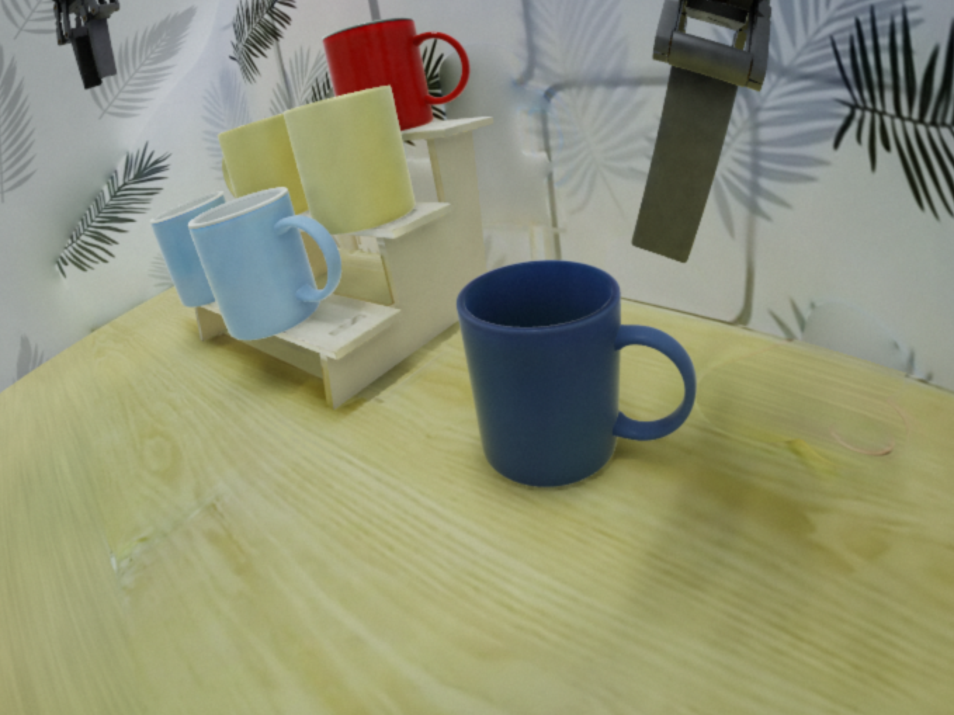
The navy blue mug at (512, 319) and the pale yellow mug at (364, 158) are 5.9 inches apart.
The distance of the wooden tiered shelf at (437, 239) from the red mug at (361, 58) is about 6.4 inches.
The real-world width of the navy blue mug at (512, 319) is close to 4.1 inches.
